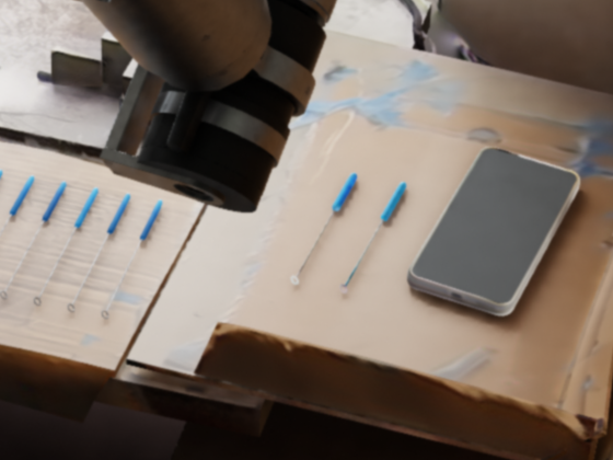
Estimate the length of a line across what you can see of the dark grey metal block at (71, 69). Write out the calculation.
Real size ≈ 4.0 cm
Opposite edges: (51, 63), (102, 80)
Apparent size = √((102 − 51)² + (80 − 63)²) = 54 px
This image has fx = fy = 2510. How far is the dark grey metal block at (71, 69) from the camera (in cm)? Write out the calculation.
Distance from the camera = focal length × real size ÷ apparent size = 2510 × 4.0 ÷ 54 = 185.9 cm
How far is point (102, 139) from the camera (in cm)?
184.5
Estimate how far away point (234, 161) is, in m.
1.402
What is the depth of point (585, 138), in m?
1.903
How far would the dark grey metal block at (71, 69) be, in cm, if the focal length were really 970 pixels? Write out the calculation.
Distance from the camera = focal length × real size ÷ apparent size = 970 × 4.0 ÷ 54 = 71.9 cm
